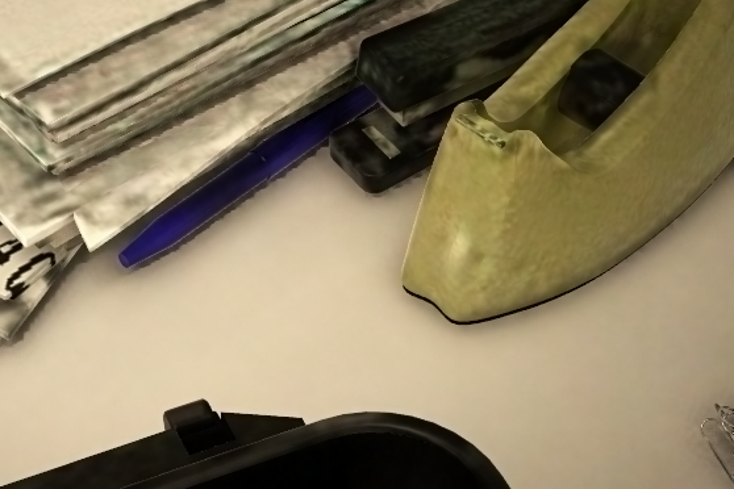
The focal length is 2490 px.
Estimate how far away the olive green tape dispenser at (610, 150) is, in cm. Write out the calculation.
Physical size ≈ 8.0 cm
Edge pixels: (532, 55), (670, 222)
Size in pixels = √((670 - 532)² + (222 - 55)²) = 217 px
Distance from the camera = focal length × physical size / size in pixels = 2490 × 8.0 / 217 = 91.8 cm
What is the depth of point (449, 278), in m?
0.880
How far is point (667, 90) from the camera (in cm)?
89.6
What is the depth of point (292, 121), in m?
0.938
